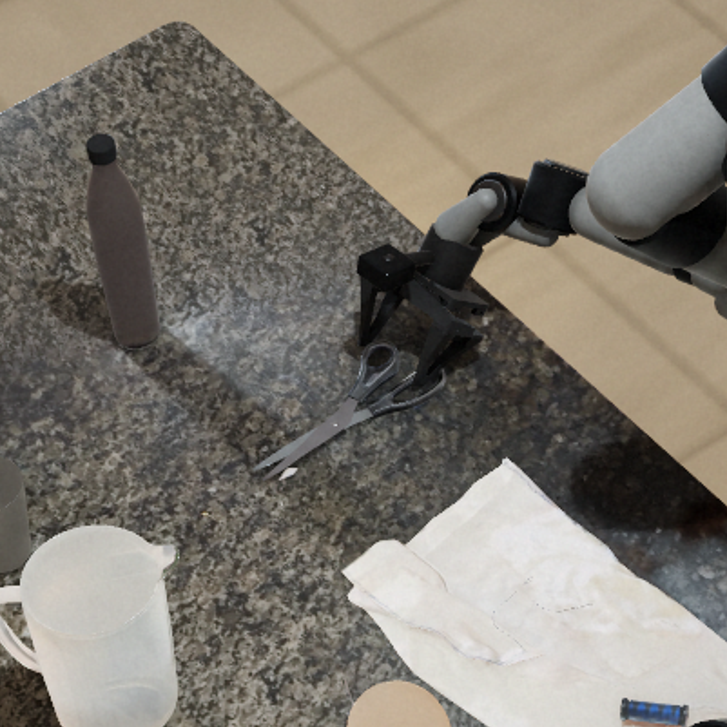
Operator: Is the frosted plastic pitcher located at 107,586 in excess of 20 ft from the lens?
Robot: Nope
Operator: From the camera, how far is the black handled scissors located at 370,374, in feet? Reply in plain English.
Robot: The black handled scissors located at 370,374 lies at roughly 9.9 ft from the camera.
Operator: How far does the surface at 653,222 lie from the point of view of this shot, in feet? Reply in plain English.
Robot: The surface at 653,222 is at a depth of 8.4 ft.
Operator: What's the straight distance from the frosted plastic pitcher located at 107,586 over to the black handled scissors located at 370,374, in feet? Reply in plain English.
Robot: The frosted plastic pitcher located at 107,586 and the black handled scissors located at 370,374 sit about 1.3 ft from each other.
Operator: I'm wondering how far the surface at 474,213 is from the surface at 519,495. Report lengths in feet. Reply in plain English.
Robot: The surface at 519,495 and the surface at 474,213 are 0.9 ft apart.
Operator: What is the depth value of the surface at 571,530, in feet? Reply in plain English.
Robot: The surface at 571,530 has a depth from the camera of 9.5 ft.
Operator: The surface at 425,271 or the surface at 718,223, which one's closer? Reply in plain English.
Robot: Between the surface at 425,271 and the surface at 718,223, the nearer to the camera turns out to be the surface at 718,223.
